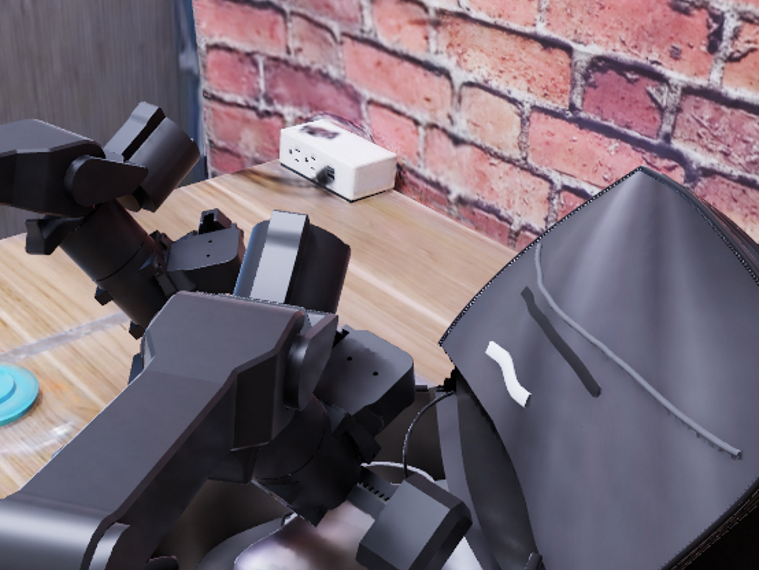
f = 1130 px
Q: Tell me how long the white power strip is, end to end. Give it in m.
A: 0.16m
